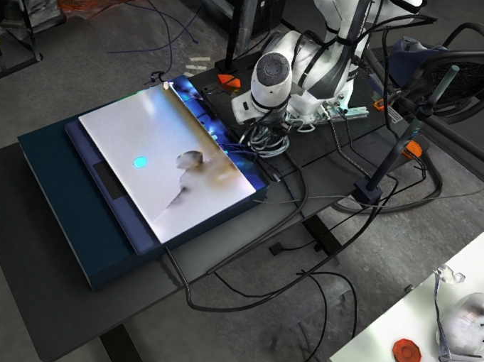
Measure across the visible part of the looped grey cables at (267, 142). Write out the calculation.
Physical size: about 10.4 cm
Opposite edges: (250, 135), (284, 150)
Size in the image = sqrt((284 - 250)^2 + (150 - 135)^2) = 37 px
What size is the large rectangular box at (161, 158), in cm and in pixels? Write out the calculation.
Physical size: about 29.8 cm
Opposite edges: (102, 193), (208, 132)
Size in the image = sqrt((208 - 102)^2 + (193 - 132)^2) = 122 px
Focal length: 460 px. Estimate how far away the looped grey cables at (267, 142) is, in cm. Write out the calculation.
Depth = focal length * physical size / size in the image = 460 * 10.4 / 37 = 129.3 cm
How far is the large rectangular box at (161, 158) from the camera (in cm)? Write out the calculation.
Depth = focal length * physical size / size in the image = 460 * 29.8 / 122 = 112.4 cm
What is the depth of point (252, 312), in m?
1.814
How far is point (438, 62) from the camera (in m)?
1.390
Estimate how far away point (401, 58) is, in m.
1.779
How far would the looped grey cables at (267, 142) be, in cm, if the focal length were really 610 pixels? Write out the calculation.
Depth = focal length * physical size / size in the image = 610 * 10.4 / 37 = 171.5 cm
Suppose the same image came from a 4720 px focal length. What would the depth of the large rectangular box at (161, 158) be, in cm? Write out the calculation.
Depth = focal length * physical size / size in the image = 4720 * 29.8 / 122 = 1152.9 cm
